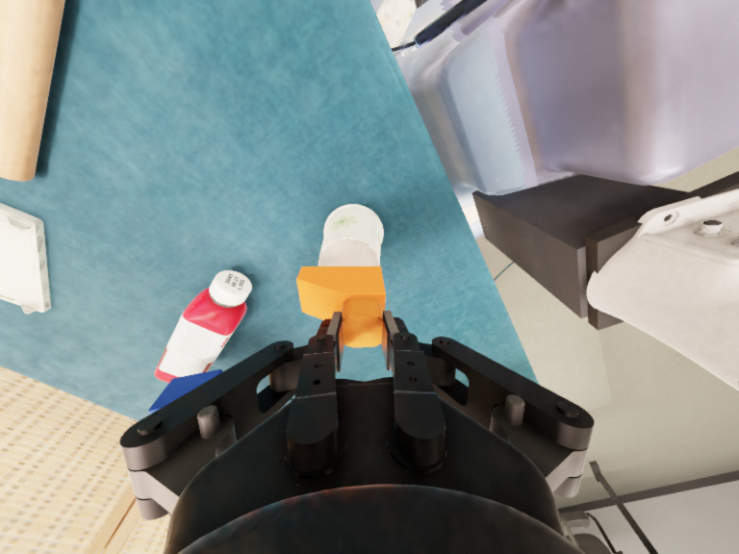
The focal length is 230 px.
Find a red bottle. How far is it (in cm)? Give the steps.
Pixel: (213, 321)
Opposite edges: (177, 324), (220, 352)
Size in pixels = √((220 - 177)² + (352 - 324)²) = 51 px
True size ≈ 6.0 cm
Depth = focal length · true size / size in pixels = 230 · 6.0 / 51 = 27.1 cm
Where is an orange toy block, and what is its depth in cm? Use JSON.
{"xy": [357, 311], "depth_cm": 14.2}
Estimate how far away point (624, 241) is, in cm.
27.7
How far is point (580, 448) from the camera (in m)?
0.064
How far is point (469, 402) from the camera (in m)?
0.093
